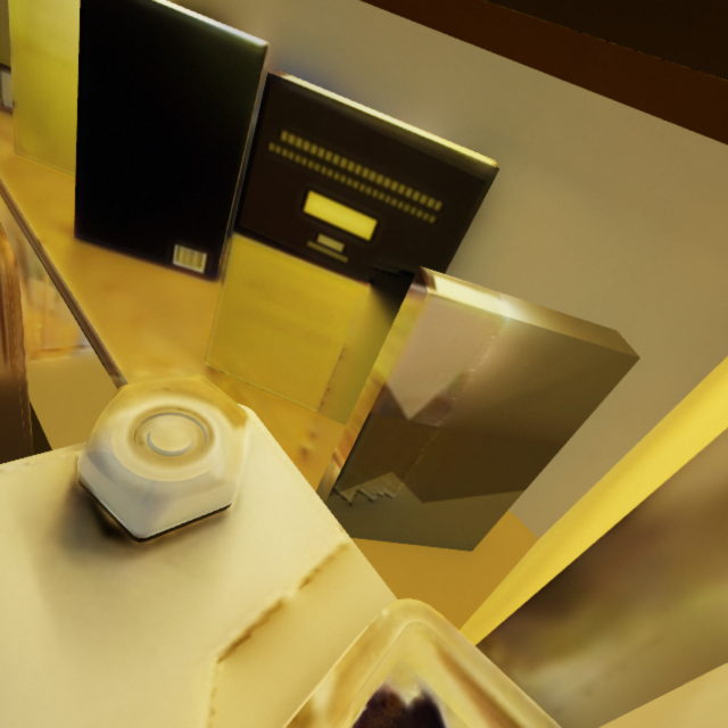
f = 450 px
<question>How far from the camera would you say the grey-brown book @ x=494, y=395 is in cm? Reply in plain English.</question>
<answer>From the look of it, the grey-brown book @ x=494, y=395 is 27.4 centimeters from the camera.</answer>
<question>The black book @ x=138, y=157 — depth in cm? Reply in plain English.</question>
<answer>The depth at the black book @ x=138, y=157 is 48.9 centimeters.</answer>
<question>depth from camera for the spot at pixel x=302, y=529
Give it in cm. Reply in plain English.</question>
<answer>The spot at pixel x=302, y=529 lies at roughly 20.5 centimeters from the camera.</answer>
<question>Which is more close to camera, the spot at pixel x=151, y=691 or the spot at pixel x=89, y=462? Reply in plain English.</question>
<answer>Comparing the spot at pixel x=151, y=691 and the spot at pixel x=89, y=462, the smaller distance from the camera belongs to the spot at pixel x=151, y=691.</answer>
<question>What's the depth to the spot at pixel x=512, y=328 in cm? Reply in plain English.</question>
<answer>From the lens, the spot at pixel x=512, y=328 is about 24.4 centimeters away.</answer>
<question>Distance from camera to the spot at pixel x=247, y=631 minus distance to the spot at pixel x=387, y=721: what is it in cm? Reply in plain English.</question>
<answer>The extra depth of the spot at pixel x=247, y=631 over the spot at pixel x=387, y=721 is 2.3 centimeters.</answer>
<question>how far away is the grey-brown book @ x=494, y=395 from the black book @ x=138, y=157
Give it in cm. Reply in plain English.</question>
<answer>The grey-brown book @ x=494, y=395 lies at a distance from the black book @ x=138, y=157 of about 46.2 centimeters.</answer>
